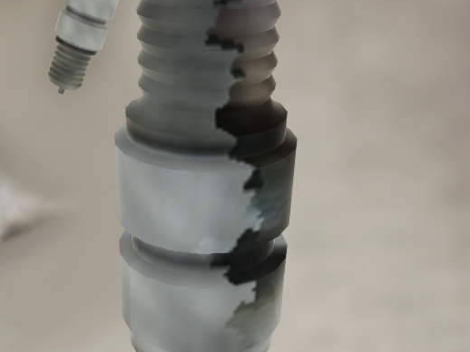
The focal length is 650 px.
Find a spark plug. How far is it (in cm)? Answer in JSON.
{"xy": [238, 178], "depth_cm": 5.8}
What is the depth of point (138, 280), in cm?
6.6
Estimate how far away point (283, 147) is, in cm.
6.1
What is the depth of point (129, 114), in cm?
6.2
